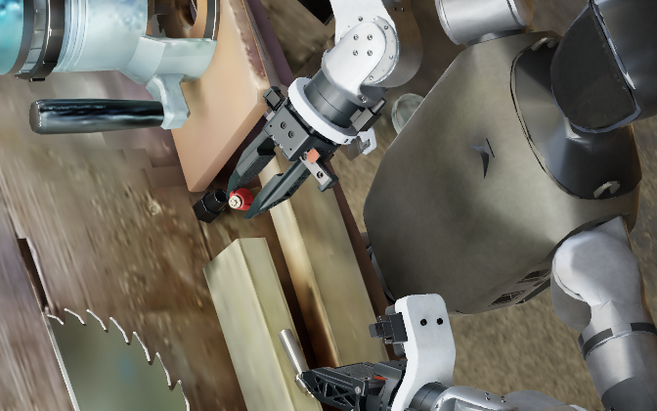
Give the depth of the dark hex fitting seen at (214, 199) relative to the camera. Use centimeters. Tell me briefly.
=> Estimated at 178 centimeters.
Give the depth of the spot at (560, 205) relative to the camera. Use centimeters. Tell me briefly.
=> Estimated at 176 centimeters.
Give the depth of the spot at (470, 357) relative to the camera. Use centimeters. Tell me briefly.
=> Estimated at 316 centimeters.
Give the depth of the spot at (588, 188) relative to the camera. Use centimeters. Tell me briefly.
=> Estimated at 176 centimeters.
